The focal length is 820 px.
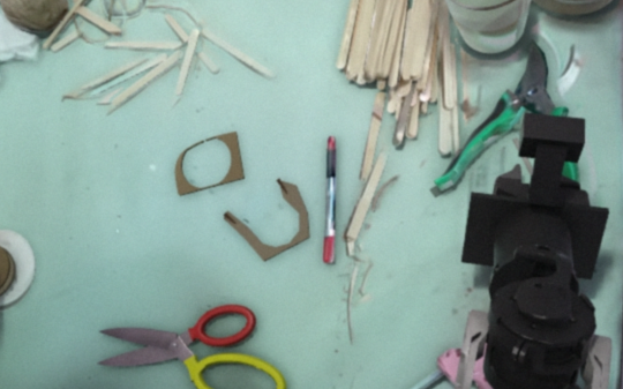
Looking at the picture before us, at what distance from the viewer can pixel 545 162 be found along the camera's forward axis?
22.98 inches

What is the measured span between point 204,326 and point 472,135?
11.91 inches

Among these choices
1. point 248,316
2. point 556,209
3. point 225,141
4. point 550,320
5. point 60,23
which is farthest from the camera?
point 60,23

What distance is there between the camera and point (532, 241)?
1.930 ft

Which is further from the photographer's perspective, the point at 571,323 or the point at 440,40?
the point at 440,40

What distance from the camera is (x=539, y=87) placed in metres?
0.736

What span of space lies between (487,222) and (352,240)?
15.2cm

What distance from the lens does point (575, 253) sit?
638 mm

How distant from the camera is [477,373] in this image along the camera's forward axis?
26.55 inches

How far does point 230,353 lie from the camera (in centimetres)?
74.7

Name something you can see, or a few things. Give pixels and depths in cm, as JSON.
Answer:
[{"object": "scissors", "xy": [162, 352], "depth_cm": 76.9}, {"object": "long wood strip", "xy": [368, 186], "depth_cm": 76.1}, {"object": "green pruning shears", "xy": [531, 99], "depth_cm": 73.4}, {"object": "craft stick", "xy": [388, 49], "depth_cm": 77.8}, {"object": "curved brown cardboard offcut", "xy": [294, 197], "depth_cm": 77.6}]

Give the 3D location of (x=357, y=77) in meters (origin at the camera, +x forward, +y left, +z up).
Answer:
(0.782, -0.044, 0.111)

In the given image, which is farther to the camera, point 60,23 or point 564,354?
point 60,23

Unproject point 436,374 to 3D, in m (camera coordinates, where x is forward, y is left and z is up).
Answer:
(0.690, -0.106, -0.152)

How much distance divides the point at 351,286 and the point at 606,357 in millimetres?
271

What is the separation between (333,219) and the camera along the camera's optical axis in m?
0.756

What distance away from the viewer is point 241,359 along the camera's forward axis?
74.2 centimetres

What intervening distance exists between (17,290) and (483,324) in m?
0.508
